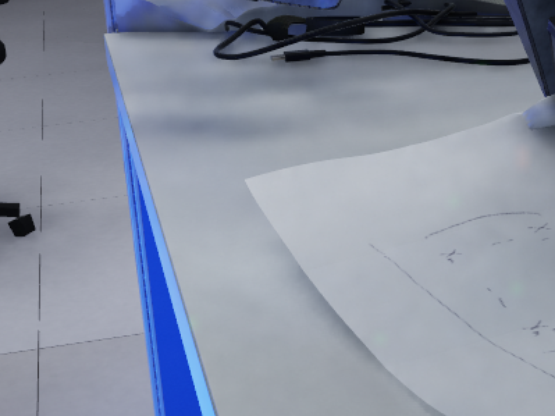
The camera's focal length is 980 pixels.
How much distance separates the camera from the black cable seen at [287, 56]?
664 mm.

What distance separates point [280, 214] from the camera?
350 mm.

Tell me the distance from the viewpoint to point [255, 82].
623 mm.

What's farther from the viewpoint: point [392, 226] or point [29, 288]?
Point [29, 288].

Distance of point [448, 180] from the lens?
373 mm.

